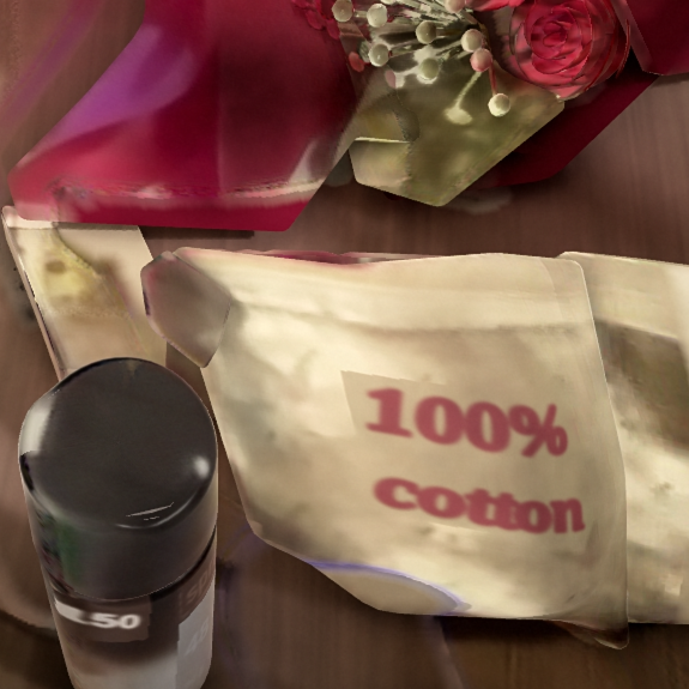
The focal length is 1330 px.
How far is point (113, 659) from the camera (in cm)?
34.1
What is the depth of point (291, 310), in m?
0.329
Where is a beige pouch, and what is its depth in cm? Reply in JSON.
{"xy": [391, 367], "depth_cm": 31.8}
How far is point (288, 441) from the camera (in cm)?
34.3
